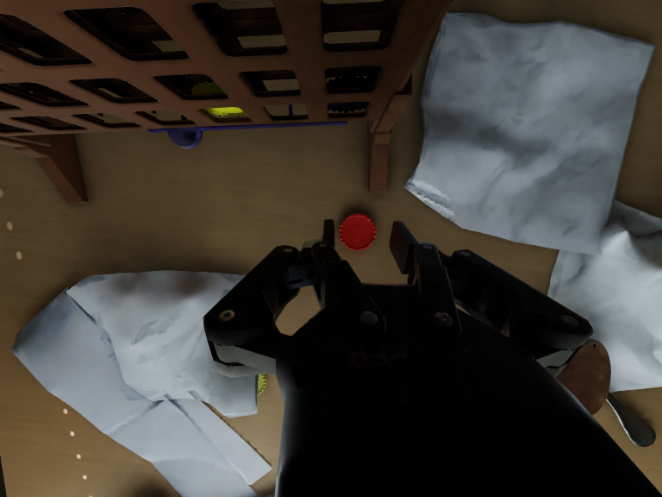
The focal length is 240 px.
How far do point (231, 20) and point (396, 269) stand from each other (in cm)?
19.3

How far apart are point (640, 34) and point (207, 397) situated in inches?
18.33

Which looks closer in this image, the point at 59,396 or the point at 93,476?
the point at 59,396

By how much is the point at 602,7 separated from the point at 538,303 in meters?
0.255

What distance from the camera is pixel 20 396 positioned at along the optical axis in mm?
248

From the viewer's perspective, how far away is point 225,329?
0.253 ft

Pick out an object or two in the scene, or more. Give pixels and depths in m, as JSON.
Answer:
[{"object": "white napkin", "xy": [565, 116], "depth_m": 0.188}, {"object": "brown game rack", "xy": [67, 33], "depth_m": 0.069}, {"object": "red disc", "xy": [360, 233], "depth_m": 0.207}, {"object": "creased white paper", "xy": [184, 443], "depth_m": 0.250}, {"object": "spoon", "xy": [639, 434], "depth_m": 0.237}]

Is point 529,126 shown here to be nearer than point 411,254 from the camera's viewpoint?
No

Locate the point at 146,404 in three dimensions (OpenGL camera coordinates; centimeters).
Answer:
(-18.6, -15.7, -23.8)

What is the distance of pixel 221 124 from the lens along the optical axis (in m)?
0.148

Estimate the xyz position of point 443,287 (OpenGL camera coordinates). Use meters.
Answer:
(0.044, -0.015, -0.092)

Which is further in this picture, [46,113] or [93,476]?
[93,476]

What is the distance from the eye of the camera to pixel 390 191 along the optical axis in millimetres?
205

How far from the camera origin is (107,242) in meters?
0.217

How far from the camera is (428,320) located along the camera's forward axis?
78 millimetres

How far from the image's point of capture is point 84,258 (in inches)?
8.68

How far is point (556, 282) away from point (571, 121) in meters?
0.136

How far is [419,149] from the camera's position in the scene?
0.199 meters
